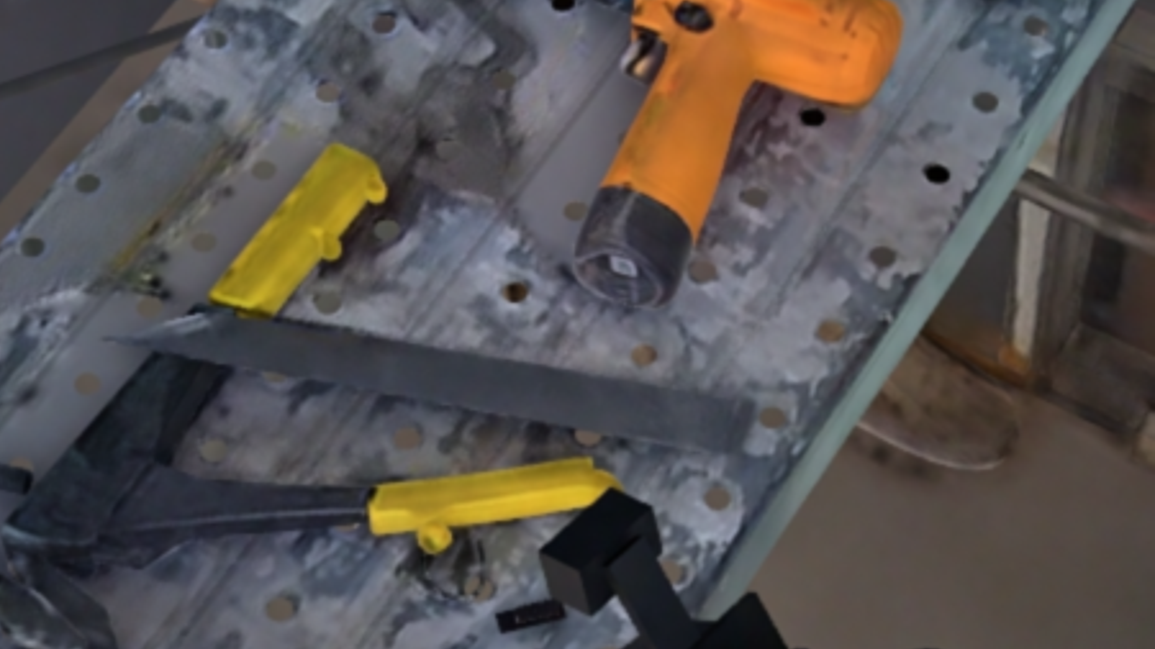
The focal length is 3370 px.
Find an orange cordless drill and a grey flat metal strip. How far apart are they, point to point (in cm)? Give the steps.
Orange cordless drill: at (701, 29), depth ≈ 161.0 cm
Grey flat metal strip: at (352, 360), depth ≈ 153.1 cm
Difference in the image plane ≈ 22.4 cm
Depth difference = 161.0 − 153.1 = 7.9 cm
Straight-line distance = √(difference in the image plane² + depth difference²) = √(22.4² + 7.9²) = 23.8 cm
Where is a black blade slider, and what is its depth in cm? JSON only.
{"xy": [530, 611], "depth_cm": 146.6}
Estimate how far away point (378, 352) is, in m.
1.533
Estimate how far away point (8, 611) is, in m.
1.463
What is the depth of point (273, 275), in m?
1.558
